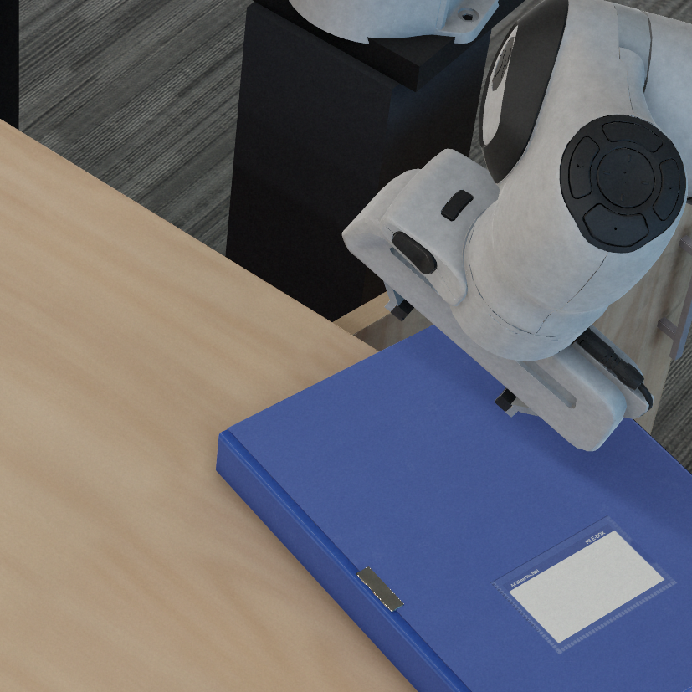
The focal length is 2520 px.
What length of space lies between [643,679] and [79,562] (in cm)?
35.5

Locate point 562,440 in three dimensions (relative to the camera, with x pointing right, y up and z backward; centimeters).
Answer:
(14.0, -6.1, -162.4)

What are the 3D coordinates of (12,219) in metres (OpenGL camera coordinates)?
(-0.234, 0.089, -1.765)

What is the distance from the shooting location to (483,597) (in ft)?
5.02

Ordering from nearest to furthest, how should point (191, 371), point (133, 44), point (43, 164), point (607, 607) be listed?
1. point (607, 607)
2. point (191, 371)
3. point (43, 164)
4. point (133, 44)

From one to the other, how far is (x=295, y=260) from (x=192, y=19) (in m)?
1.28

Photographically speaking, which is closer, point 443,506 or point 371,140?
point 443,506

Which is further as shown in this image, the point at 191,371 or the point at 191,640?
the point at 191,371

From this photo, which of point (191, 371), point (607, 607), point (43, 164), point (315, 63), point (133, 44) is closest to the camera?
point (607, 607)

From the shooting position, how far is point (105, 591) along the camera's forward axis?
1.55 metres

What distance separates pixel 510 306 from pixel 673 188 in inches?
5.12

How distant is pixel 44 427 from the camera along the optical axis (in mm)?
1639

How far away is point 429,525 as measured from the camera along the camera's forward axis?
5.130 ft

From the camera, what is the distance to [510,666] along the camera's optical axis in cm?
149.6

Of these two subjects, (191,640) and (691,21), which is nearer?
(191,640)

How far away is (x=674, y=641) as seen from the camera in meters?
1.52

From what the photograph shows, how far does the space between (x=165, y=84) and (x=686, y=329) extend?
1289 mm

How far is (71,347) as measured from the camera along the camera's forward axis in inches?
66.48

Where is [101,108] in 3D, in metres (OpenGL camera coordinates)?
(-0.308, 0.299, -3.173)

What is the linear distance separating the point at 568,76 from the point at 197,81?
191.5 centimetres

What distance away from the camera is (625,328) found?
205.8 centimetres

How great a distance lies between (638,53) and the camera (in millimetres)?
1363

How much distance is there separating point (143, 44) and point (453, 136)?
1281mm
